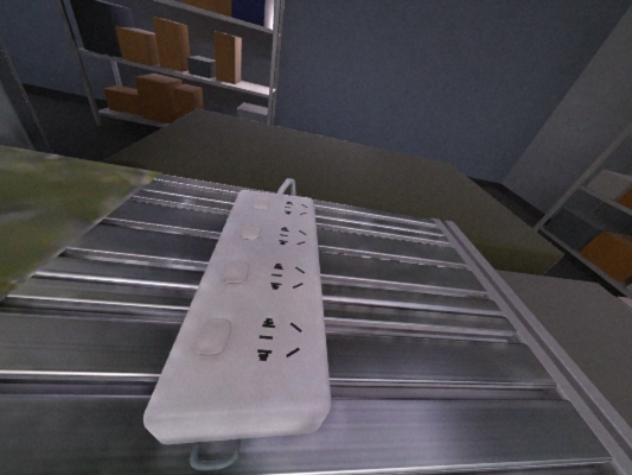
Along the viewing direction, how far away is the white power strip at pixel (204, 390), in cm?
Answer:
around 9.8 centimetres
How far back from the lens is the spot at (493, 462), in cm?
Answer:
around 12.3 centimetres
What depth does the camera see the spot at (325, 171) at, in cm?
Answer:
around 54.3 centimetres
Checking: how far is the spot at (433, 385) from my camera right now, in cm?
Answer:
around 15.3 centimetres
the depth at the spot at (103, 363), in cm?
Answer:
around 12.7 centimetres
